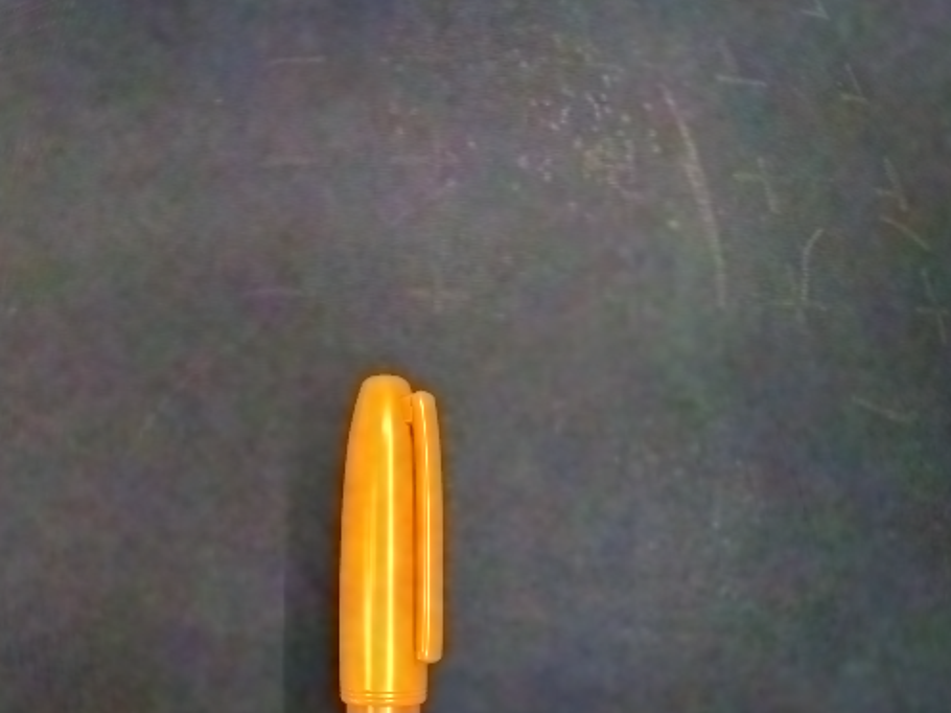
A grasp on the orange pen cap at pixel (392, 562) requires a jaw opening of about 1.5 centimeters.
